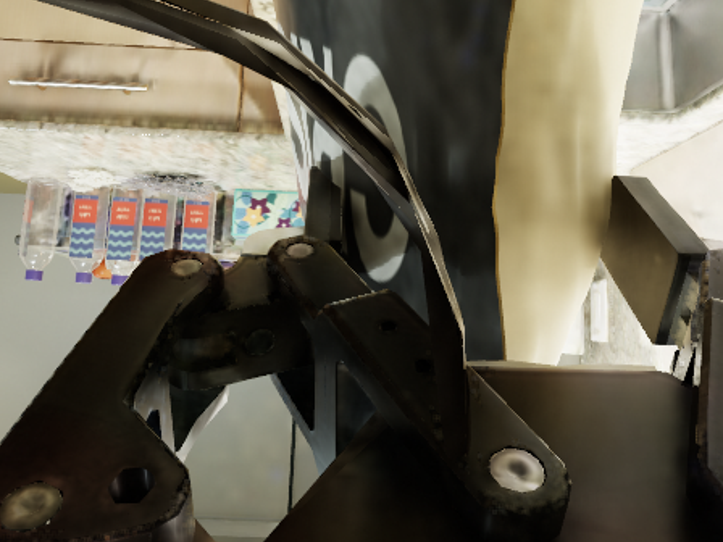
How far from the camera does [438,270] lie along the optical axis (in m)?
0.070

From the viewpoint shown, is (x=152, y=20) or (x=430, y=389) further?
(x=430, y=389)

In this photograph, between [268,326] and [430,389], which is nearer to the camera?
[430,389]

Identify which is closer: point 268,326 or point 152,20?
point 152,20

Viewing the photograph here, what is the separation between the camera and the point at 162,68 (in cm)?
103.9

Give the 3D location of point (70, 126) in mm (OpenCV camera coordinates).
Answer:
(-422, -210, 992)

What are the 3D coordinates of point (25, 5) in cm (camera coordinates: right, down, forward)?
(-52.0, -41.0, 103.8)

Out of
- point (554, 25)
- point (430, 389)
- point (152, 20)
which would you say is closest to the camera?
point (152, 20)

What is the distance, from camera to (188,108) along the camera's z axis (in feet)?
3.397

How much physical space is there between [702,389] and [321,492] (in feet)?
0.157

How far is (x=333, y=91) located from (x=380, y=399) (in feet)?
0.130

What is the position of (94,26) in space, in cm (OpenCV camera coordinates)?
(-41.2, -37.7, 103.9)

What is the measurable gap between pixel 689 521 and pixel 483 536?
0.023m

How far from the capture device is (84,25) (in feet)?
3.409

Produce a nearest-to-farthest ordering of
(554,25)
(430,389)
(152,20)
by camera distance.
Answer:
1. (152,20)
2. (430,389)
3. (554,25)

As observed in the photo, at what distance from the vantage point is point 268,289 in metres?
0.118

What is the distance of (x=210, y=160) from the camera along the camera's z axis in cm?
113.7

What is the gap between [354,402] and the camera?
0.104m

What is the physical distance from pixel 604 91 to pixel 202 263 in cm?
8.5

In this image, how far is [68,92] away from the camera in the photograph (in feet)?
3.381

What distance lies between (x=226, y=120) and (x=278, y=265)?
96.8 centimetres

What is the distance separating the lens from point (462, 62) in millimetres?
113
